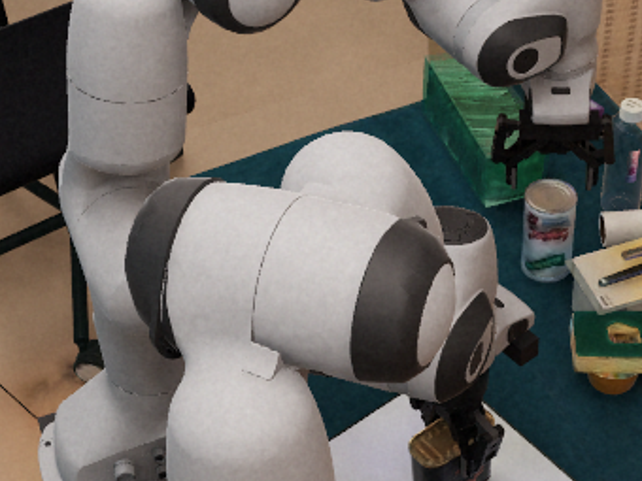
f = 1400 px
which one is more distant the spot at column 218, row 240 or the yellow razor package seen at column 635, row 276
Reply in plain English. The yellow razor package seen at column 635, row 276 sits farther back.
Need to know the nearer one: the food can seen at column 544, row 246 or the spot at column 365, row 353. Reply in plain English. It looks like the spot at column 365, row 353 is nearer.
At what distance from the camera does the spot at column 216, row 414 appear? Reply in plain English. It's 862 millimetres away.
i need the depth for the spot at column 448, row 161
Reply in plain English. The depth is 1995 millimetres.
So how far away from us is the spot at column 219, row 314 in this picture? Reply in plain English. Estimated at 881 millimetres.
